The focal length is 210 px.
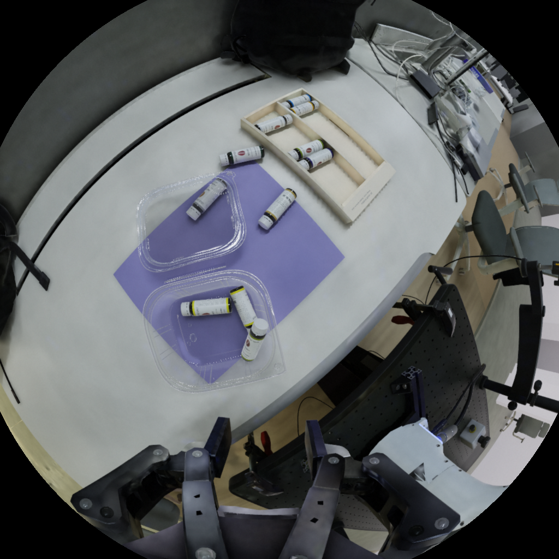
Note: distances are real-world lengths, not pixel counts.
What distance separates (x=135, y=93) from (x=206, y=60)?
20.5 cm

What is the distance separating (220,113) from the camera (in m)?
0.334

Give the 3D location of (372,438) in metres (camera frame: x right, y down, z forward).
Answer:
(0.192, 0.328, 0.324)

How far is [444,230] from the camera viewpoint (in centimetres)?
42.7

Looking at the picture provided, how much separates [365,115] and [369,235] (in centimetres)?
33.1

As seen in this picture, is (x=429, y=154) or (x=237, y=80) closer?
(x=237, y=80)

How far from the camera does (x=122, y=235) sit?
0.988ft

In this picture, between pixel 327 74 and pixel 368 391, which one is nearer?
pixel 368 391

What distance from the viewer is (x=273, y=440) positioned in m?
1.055

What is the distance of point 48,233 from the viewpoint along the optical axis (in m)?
0.263

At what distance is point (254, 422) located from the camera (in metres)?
0.338

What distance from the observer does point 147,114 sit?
303mm

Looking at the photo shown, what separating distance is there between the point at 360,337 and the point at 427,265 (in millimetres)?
1284

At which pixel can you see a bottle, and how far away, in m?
(250, 347), 0.295 m

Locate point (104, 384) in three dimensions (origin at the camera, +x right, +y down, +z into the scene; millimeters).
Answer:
(-346, 207, 284)

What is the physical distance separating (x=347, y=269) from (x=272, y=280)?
0.454ft

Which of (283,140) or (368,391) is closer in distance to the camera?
(368,391)

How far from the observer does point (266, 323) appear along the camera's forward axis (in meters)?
0.286
